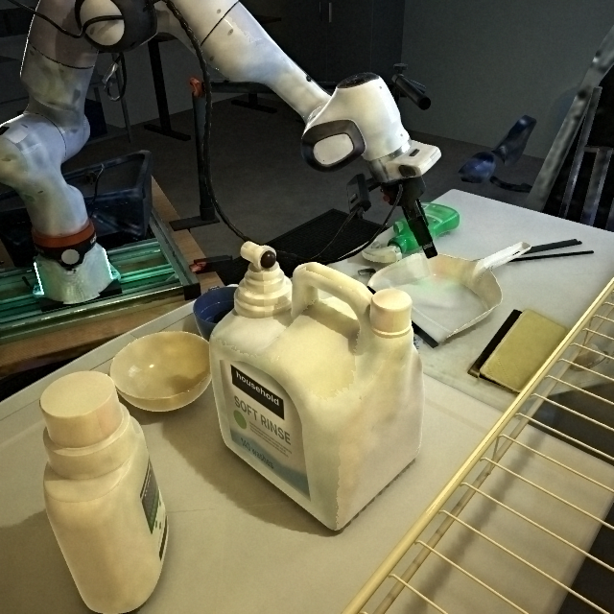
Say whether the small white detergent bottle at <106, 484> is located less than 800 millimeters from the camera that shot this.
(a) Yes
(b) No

(a) Yes

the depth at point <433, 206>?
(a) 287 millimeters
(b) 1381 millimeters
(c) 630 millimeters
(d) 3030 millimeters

(b) 1381 millimeters

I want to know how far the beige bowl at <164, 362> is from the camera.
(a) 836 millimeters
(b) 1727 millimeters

(a) 836 millimeters

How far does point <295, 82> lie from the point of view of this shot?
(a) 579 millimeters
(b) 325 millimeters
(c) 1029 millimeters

(c) 1029 millimeters

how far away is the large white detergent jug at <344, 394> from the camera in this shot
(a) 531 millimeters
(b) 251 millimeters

(a) 531 millimeters

